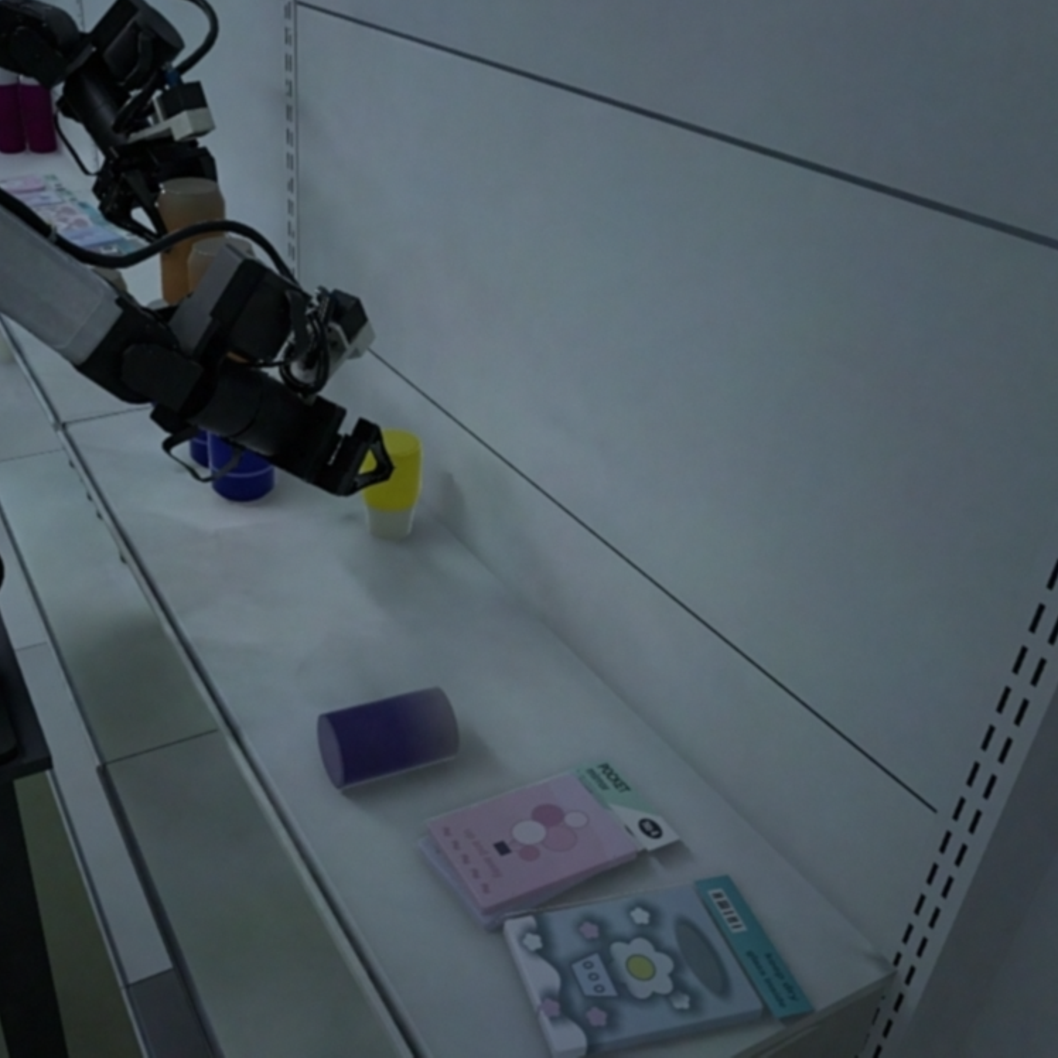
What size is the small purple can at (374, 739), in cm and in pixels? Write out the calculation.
Physical span ~ 9.6 cm
Edge pixels: (321, 753), (456, 719)
Apparent span = sqrt((456 - 321)**2 + (753 - 719)**2) = 139 px
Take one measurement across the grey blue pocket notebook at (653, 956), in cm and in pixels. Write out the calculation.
Physical span ~ 9.3 cm
Edge pixels: (640, 889), (671, 1039)
Apparent span = sqrt((671 - 640)**2 + (1039 - 889)**2) = 153 px
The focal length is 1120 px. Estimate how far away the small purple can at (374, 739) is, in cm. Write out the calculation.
Depth = focal length * physical span / apparent span = 1120 * 9.6 / 139 = 77.4 cm
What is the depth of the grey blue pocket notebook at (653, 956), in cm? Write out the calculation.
Depth = focal length * physical span / apparent span = 1120 * 9.3 / 153 = 68.1 cm
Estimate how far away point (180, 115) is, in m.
1.020
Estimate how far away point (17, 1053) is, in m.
1.029
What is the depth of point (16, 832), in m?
0.904
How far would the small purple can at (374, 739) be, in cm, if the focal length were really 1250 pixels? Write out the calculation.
Depth = focal length * physical span / apparent span = 1250 * 9.6 / 139 = 86.3 cm
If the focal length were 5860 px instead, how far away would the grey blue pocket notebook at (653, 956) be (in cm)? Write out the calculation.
Depth = focal length * physical span / apparent span = 5860 * 9.3 / 153 = 356.2 cm
